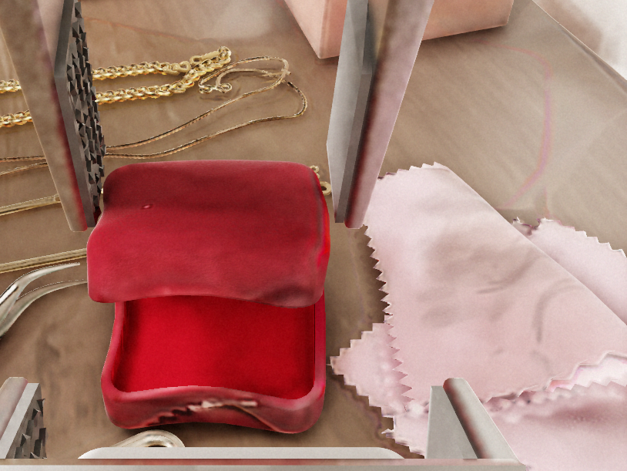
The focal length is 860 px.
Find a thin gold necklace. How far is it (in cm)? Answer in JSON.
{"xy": [276, 82], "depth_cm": 28.6}
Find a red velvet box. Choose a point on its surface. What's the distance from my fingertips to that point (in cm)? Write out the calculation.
Where the fingertips would meet: pixel (235, 443), depth ≈ 15.4 cm
Red velvet box: pixel (230, 338), depth ≈ 21.0 cm
Ahead = object depth − fingertip depth = 21.0 − 15.4 = 5.6 cm
Right of the fingertips ≈ -0.1 cm
Down from the fingertips ≈ -1.1 cm
Straight-line distance = √(ahead² + right² + down²) = √(5.6² + (-0.1)² + (-1.1)²) = 5.7 cm
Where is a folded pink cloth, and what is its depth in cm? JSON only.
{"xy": [497, 309], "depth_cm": 21.8}
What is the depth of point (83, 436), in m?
0.204
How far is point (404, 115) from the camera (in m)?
0.284
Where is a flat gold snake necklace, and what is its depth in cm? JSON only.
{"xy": [51, 260], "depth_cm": 23.9}
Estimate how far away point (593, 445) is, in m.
0.200
